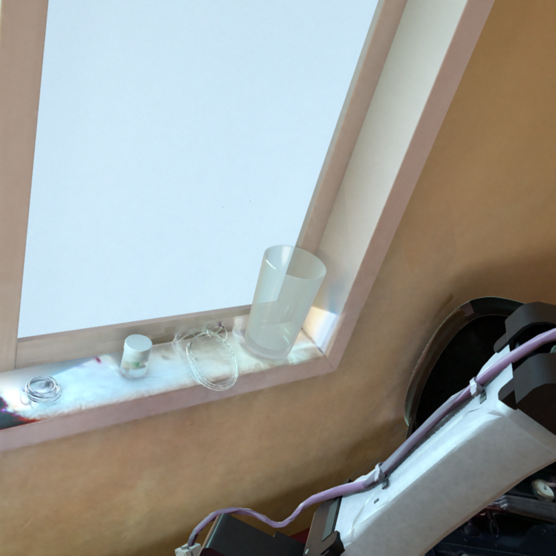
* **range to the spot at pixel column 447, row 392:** 0.903m
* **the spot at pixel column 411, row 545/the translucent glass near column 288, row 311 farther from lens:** the translucent glass near column 288, row 311
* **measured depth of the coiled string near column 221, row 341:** 0.675m
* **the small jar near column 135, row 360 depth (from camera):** 0.595m
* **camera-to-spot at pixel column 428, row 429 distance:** 0.394m
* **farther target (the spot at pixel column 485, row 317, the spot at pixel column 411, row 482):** the spot at pixel column 485, row 317
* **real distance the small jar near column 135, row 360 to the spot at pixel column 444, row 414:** 0.319m
